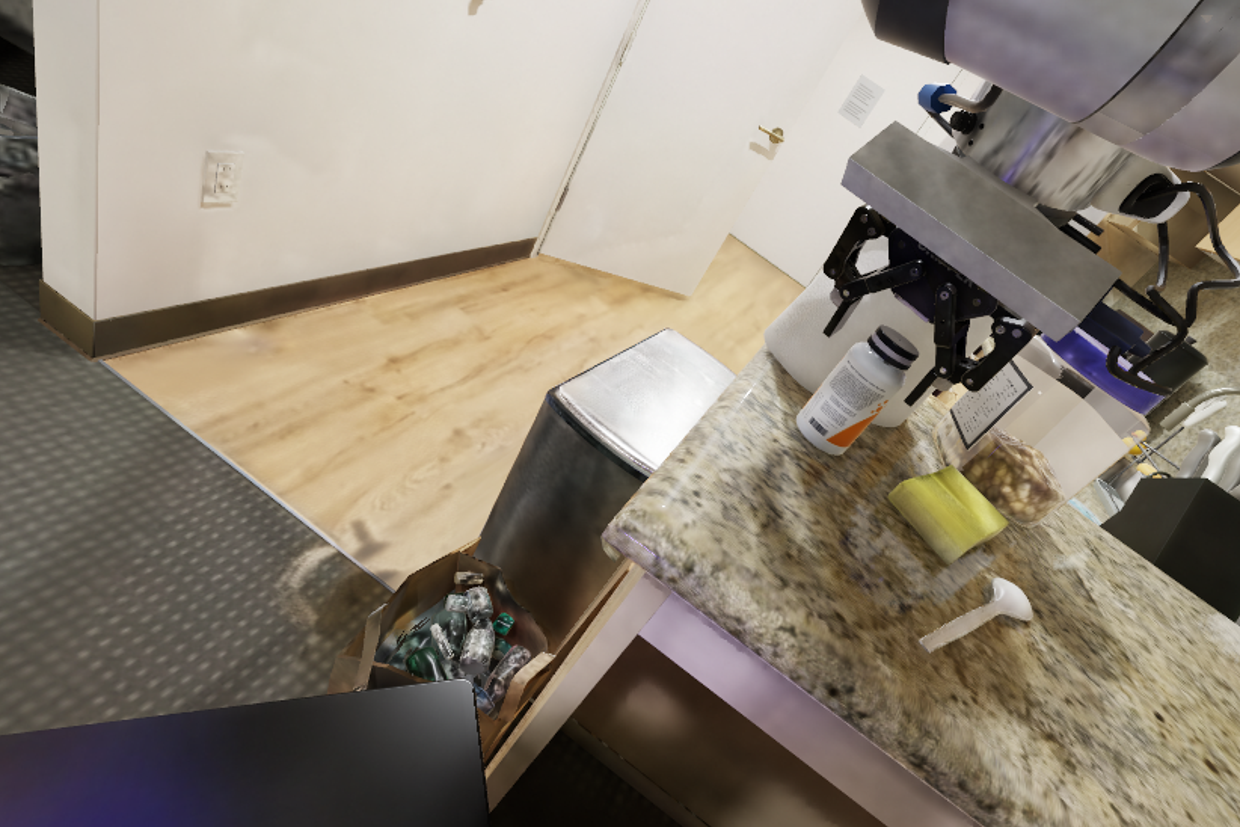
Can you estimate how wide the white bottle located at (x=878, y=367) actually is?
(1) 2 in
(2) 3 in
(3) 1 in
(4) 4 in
1
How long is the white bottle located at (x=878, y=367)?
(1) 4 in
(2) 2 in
1
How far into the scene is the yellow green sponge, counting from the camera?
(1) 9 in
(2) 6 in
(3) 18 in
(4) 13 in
3
